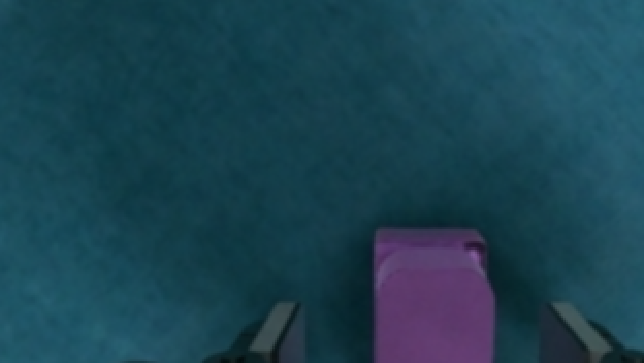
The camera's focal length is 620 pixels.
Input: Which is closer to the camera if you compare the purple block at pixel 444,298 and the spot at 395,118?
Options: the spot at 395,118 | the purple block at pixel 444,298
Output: the purple block at pixel 444,298
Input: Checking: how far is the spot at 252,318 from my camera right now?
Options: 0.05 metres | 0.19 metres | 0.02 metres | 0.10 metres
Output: 0.19 metres
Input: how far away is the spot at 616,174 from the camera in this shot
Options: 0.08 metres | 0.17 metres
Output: 0.17 metres
